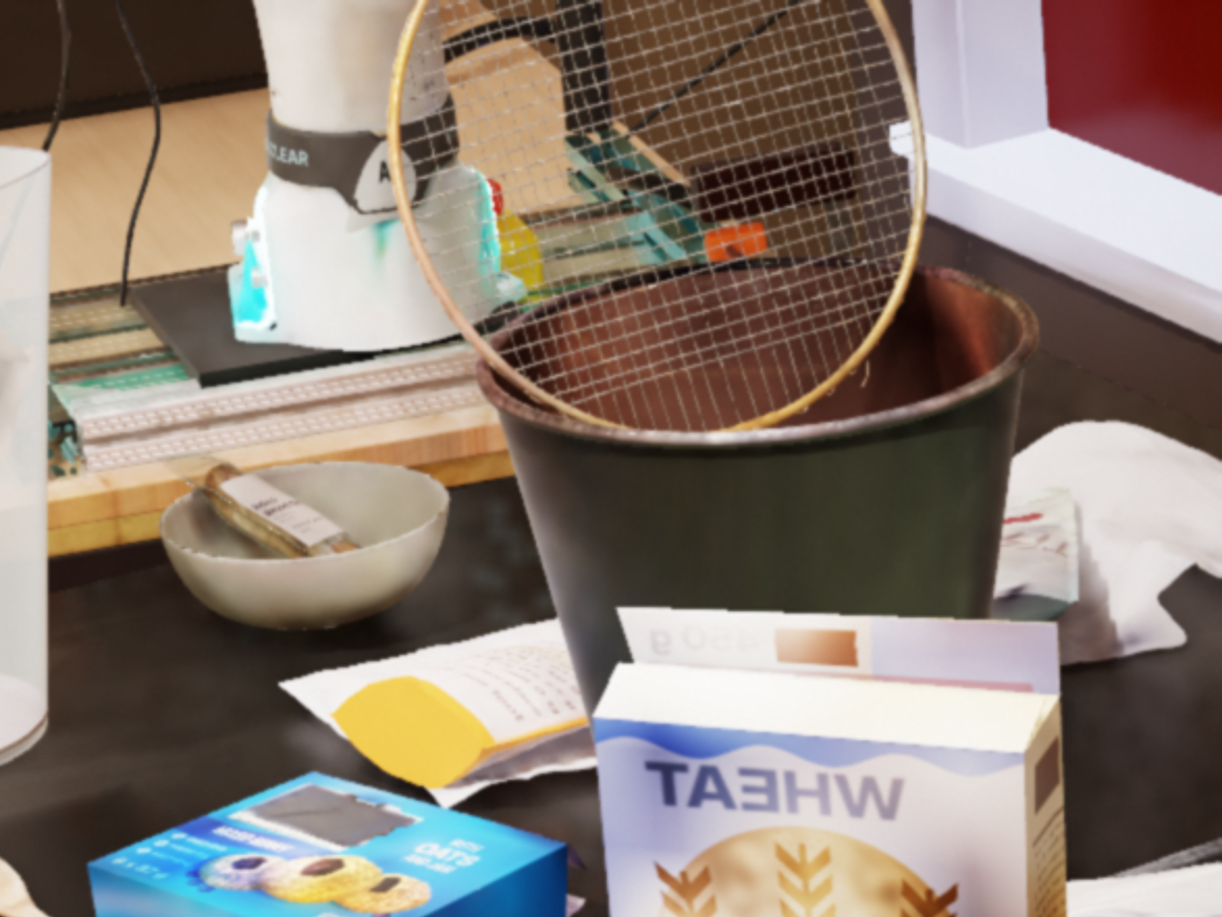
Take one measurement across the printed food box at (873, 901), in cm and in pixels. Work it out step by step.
Physical size: about 19.4 cm
Edges: (609, 910), (1066, 895)
Size in pixels = sqrt((1066 - 609)^2 + (910 - 895)^2) = 457 px
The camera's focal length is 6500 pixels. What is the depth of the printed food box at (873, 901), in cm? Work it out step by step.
Distance = focal length * physical size / size in pixels = 6500 * 19.4 / 457 = 275.9 cm
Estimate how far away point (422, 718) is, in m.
3.40
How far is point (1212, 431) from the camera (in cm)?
384.7
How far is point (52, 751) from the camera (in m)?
3.53
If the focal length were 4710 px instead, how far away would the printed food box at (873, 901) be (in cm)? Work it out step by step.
Distance = focal length * physical size / size in pixels = 4710 * 19.4 / 457 = 199.9 cm
